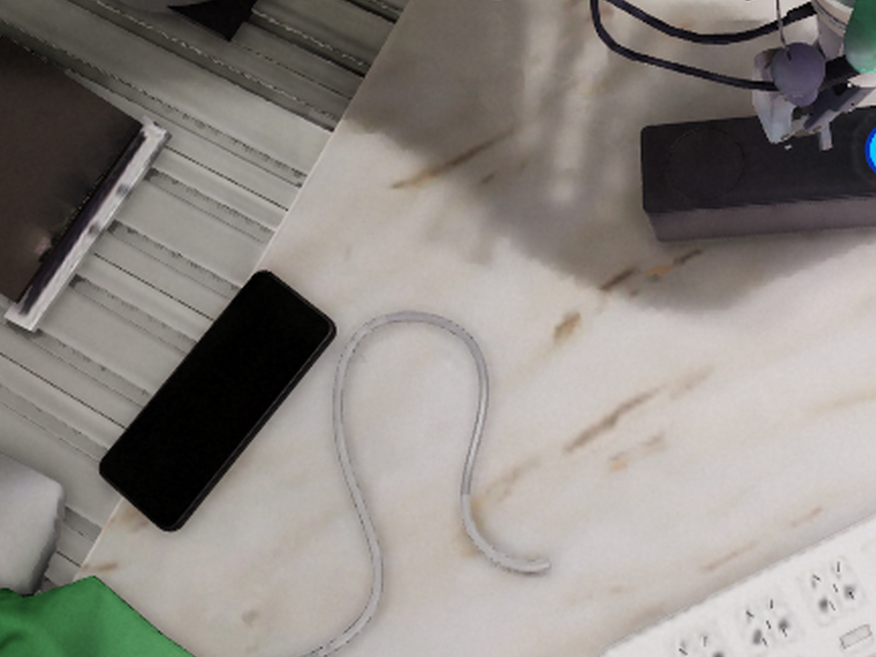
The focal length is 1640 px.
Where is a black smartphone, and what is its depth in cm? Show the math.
Position in the image: (236, 359)
Endpoints: (132, 504), (301, 296)
Apparent size = √((301 − 132)² + (504 − 296)²) = 268 px
Real size ≈ 17.2 cm
Distance from the camera = focal length × real size / apparent size = 1640 × 17.2 / 268 = 105.3 cm
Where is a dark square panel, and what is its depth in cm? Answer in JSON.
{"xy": [21, 167], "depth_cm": 115.4}
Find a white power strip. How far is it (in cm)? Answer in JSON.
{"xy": [816, 635], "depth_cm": 93.4}
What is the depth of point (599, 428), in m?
1.025
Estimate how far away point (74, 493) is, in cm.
108.3
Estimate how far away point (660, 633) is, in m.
0.951
